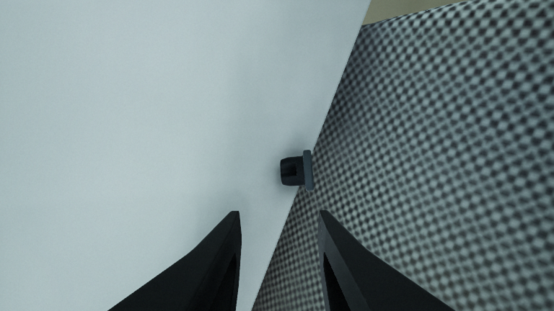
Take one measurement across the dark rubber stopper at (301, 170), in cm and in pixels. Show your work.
True span ≈ 1.5 cm
Edges: (280, 172), (313, 169)
Span in pixels = √((313 - 280)² + (172 - 169)²) = 33 px
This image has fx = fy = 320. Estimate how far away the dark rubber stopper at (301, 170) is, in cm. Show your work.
Depth = focal length · true span / span in pixels = 320 · 1.5 / 33 = 14.5 cm
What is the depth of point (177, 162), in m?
0.140
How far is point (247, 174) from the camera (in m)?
0.149
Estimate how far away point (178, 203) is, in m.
0.144
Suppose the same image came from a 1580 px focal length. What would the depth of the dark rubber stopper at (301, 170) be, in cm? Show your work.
Depth = focal length · true span / span in pixels = 1580 · 1.5 / 33 = 71.8 cm
